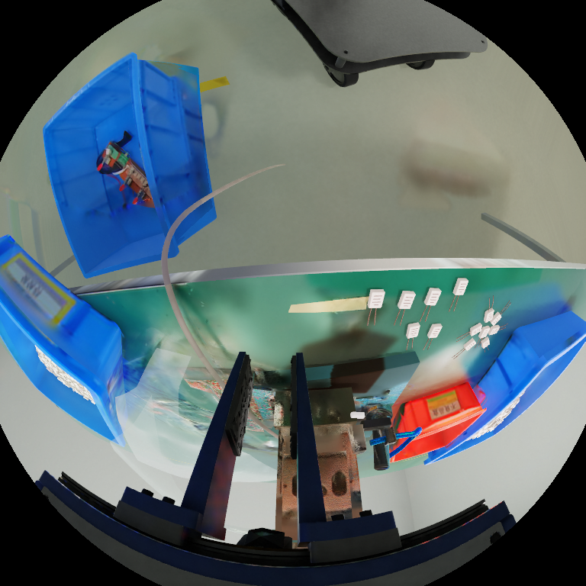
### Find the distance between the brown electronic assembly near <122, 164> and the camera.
About 470 millimetres

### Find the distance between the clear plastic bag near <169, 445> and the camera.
About 199 millimetres

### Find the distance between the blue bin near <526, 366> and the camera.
About 155 millimetres

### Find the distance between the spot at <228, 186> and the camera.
About 252 millimetres

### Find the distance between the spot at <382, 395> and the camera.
About 217 millimetres

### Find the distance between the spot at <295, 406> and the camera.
About 84 millimetres

